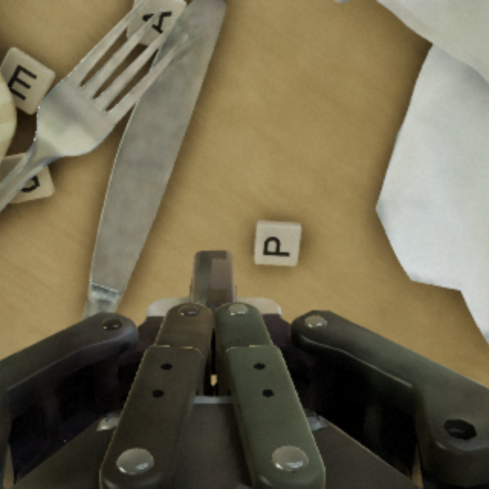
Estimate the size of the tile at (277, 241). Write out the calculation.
True size ≈ 2.0 cm
Edge pixels: (276, 265), (278, 221)
Size in pixels = sqrt((278 - 276)^2 + (265 - 221)^2) = 44 px
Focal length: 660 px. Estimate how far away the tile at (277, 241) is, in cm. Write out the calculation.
Depth = focal length * true size / size in pixels = 660 * 2.0 / 44 = 30.0 cm
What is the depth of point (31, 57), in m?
0.252
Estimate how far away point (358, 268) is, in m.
0.288
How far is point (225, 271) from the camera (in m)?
0.188
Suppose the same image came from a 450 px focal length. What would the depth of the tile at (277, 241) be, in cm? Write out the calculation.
Depth = focal length * true size / size in pixels = 450 * 2.0 / 44 = 20.5 cm
